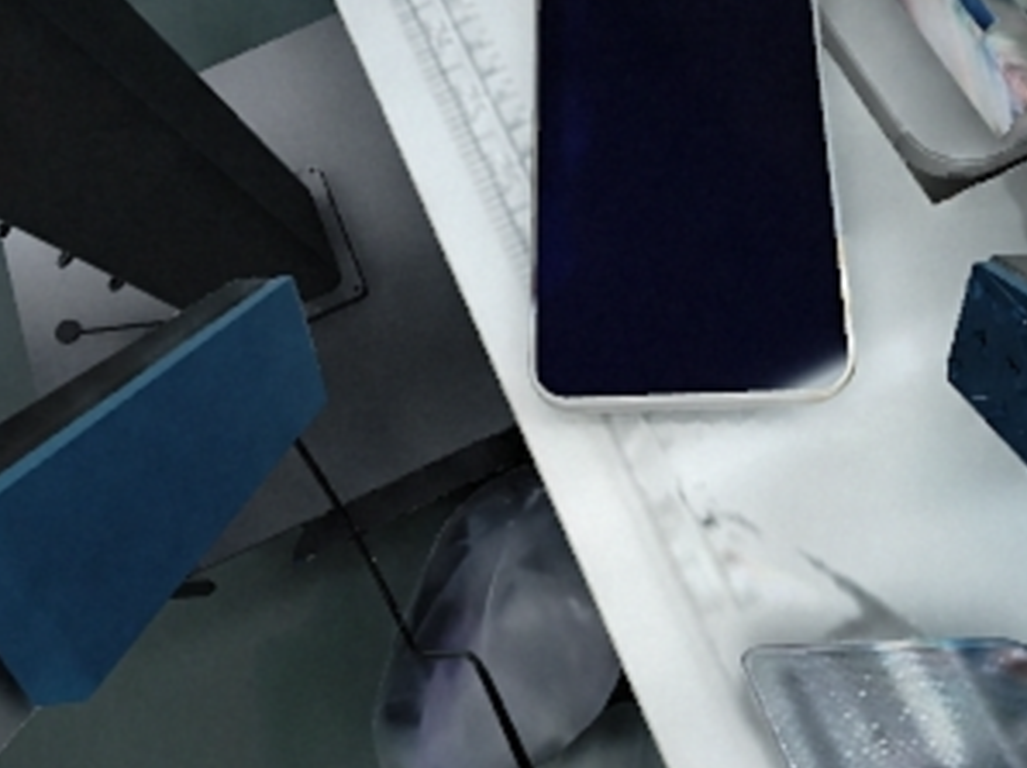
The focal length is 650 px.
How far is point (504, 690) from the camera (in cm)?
67.6
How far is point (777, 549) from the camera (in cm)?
14.9
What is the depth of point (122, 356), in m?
0.070
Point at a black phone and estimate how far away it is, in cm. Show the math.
Pixel: (656, 208)
Edges: (530, 141), (829, 131)
Size in the image = sqrt((829 - 530)^2 + (141 - 131)^2) = 299 px
True size ≈ 7.6 cm
Depth = focal length * true size / size in the image = 650 * 7.6 / 299 = 16.5 cm
